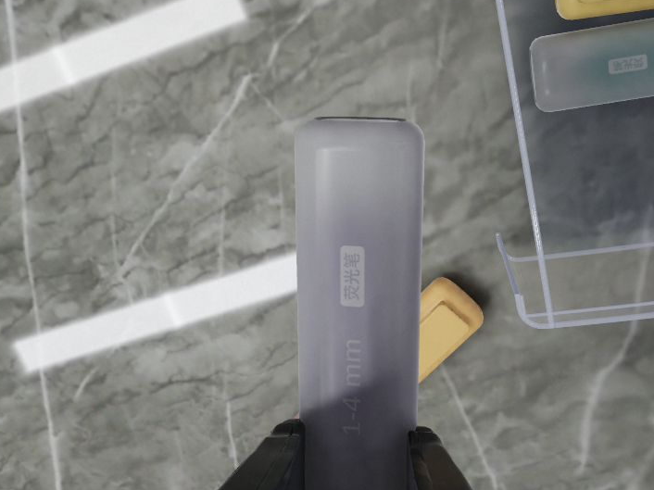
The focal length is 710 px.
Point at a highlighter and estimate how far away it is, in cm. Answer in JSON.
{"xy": [359, 338], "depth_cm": 12.8}
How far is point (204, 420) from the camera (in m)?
0.289
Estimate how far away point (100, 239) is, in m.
0.269
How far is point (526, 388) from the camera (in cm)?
27.4
